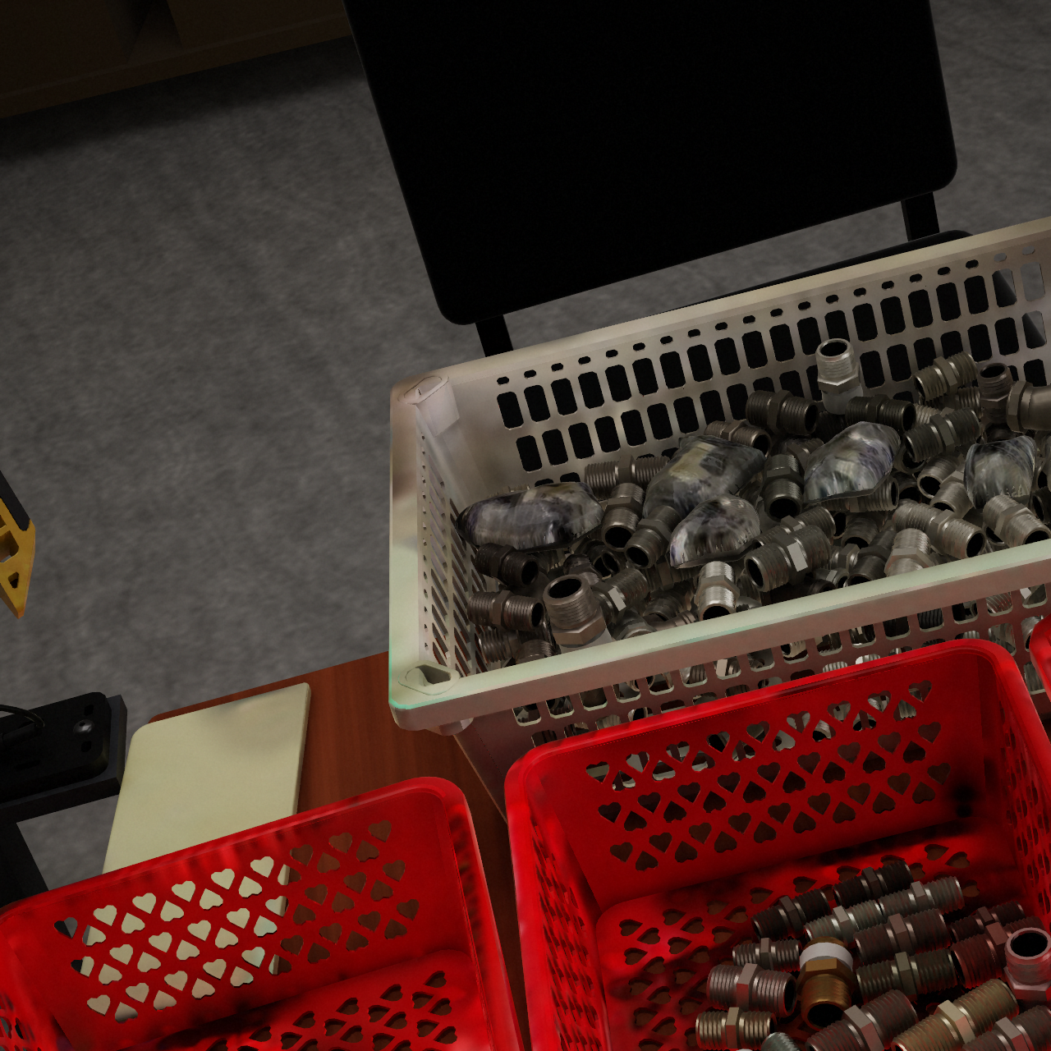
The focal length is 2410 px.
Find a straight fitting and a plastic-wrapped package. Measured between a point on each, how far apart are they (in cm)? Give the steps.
Straight fitting: pixel (964, 421), depth ≈ 132.5 cm
Plastic-wrapped package: pixel (558, 520), depth ≈ 133.8 cm
Offset in the image plane ≈ 23.0 cm
Depth offset = 133.8 - 132.5 = 1.3 cm
Total distance = sqrt(offset in the image plane^2 + depth offset^2) = sqrt(23.0^2 + 1.3^2) = 23.0 cm
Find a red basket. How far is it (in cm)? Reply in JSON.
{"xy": [452, 885], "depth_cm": 115.5}
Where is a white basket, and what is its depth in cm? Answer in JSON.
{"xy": [456, 704], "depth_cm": 114.2}
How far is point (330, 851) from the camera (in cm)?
114.9
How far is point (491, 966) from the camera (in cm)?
102.6
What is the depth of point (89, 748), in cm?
136.8
